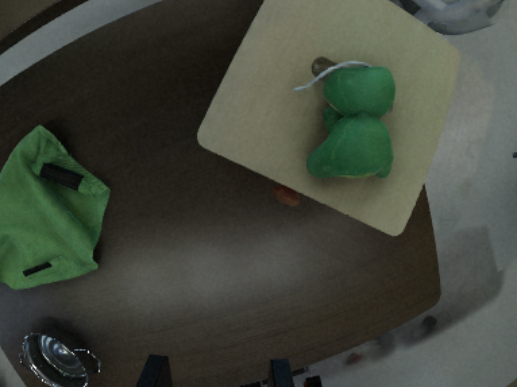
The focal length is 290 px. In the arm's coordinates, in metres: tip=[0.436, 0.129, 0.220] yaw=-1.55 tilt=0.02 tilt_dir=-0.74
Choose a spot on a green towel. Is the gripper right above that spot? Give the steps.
Green towel: pixel (58, 215)
Spot straight below the gripper: (228, 250)
Offset right in the image ≈ -0.172 m
Offset up in the image ≈ 0.034 m
Image right, in the arm's axes = (cos(yaw), sin(yaw)) = (cos(-1.55), sin(-1.55)) = (0.021, -1.000)
Image up, in the arm's axes = (-sin(yaw), cos(yaw)) = (1.000, 0.021)
Move = offset right × image right + offset up × image up = -0.172 × (0.021, -1.000) + 0.034 × (1.000, 0.021) = (0.030, 0.173) m
Goal = tip + move = (0.436, 0.129) + (0.030, 0.173) = (0.466, 0.302) m
Length of the move = √(0.030² + 0.173²) = 0.176 m
Lined up (within 0.02 m)? 0.176 ≥ 0.02, so no
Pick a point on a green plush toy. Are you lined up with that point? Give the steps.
Green plush toy: pixel (359, 107)
Spot straight below the gripper: (228, 250)
Offset right in the image ≈ 0.070 m
Offset up in the image ≈ 0.117 m
Image right, in the arm's axes = (cos(yaw), sin(yaw)) = (cos(-1.55), sin(-1.55)) = (0.021, -1.000)
Image up, in the arm's axes = (-sin(yaw), cos(yaw)) = (1.000, 0.021)
Move = offset right × image right + offset up × image up = 0.070 × (0.021, -1.000) + 0.117 × (1.000, 0.021) = (0.118, -0.068) m
Goal = tip + move = (0.436, 0.129) + (0.118, -0.068) = (0.554, 0.061) m
Length of the move = √(0.118² + (-0.068)²) = 0.136 m
Lined up (within 0.02 m)? 0.136 ≥ 0.02, so no
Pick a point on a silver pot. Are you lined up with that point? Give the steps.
Silver pot: pixel (41, 348)
Spot straight below the gripper: (228, 250)
Offset right in the image ≈ -0.261 m
Offset up in the image ≈ -0.167 m
Image right, in the arm's axes = (cos(yaw), sin(yaw)) = (cos(-1.55), sin(-1.55)) = (0.021, -1.000)
Image up, in the arm's axes = (-sin(yaw), cos(yaw)) = (1.000, 0.021)
Move = offset right × image right + offset up × image up = -0.261 × (0.021, -1.000) + (-0.167) × (1.000, 0.021) = (-0.172, 0.257) m
Goal = tip + move = (0.436, 0.129) + (-0.172, 0.257) = (0.264, 0.386) m
Length of the move = √((-0.172)² + 0.257²) = 0.309 m
Lined up (within 0.02 m)? 0.309 ≥ 0.02, so no
